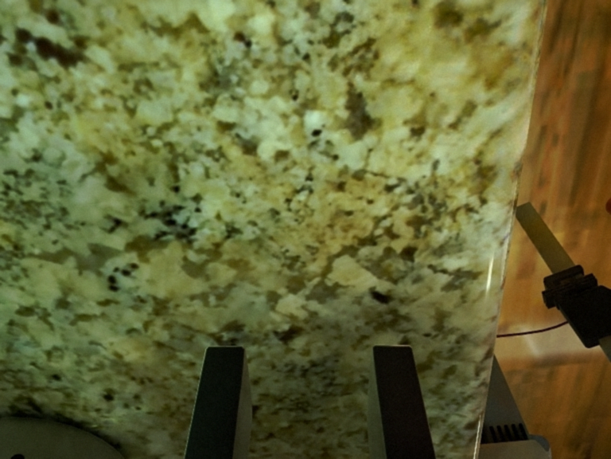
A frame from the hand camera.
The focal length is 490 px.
sideways alignment to pixel column 169, row 8 = 4.9 cm left.
pixel column 93, row 343 left/right from fingers = 11.5 cm left.
pixel column 472, row 206 left/right of gripper = Right.
